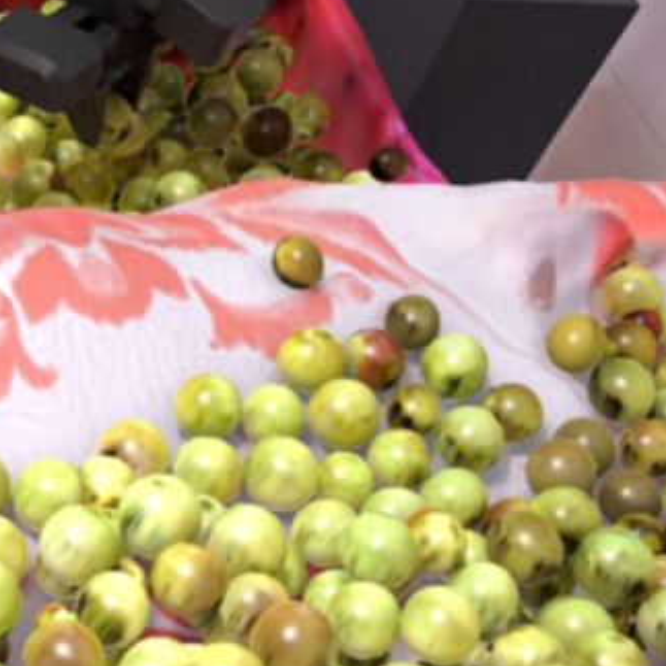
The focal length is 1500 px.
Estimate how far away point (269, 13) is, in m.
1.023
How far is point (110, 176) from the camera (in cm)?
93.0
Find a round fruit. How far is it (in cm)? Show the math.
Position in the image: (114, 137)
Endpoints: (114, 145), (123, 97)
Size in pixels = √((123 − 114)² + (145 − 97)²) = 49 px
Physical size ≈ 2.8 cm
Distance = focal length × physical size / size in pixels = 1500 × 2.8 / 49 = 85.7 cm
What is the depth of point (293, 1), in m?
1.019
